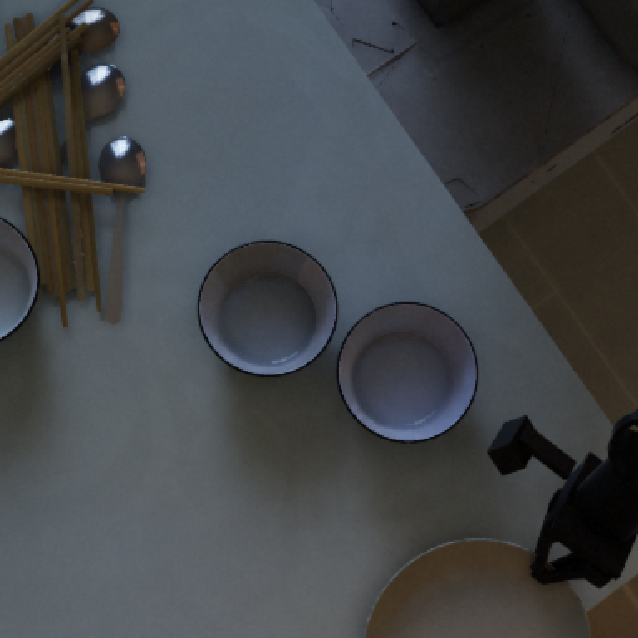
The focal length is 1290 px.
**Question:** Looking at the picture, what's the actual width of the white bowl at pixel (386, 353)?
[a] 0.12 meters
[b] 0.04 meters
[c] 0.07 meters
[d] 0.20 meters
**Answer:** [a] 0.12 meters

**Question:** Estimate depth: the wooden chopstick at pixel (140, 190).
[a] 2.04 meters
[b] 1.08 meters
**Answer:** [b] 1.08 meters

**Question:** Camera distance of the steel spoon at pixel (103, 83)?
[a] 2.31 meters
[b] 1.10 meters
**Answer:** [b] 1.10 meters

